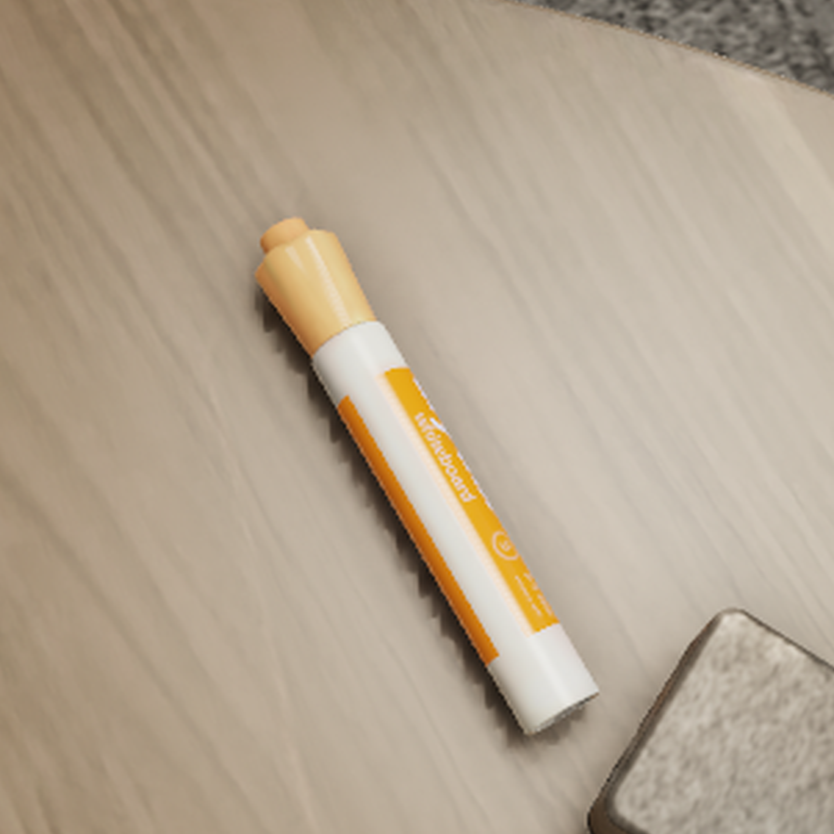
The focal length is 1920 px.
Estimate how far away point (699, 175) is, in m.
0.442
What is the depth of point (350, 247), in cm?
42.7
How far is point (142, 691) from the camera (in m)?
0.395
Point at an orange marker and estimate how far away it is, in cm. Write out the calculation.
Location: (494, 580)
Endpoints: (340, 332), (565, 716)
Apparent size = √((565 − 340)² + (716 − 332)²) = 445 px
Real size ≈ 9.3 cm
Depth = focal length × real size / apparent size = 1920 × 9.3 / 445 = 40.1 cm
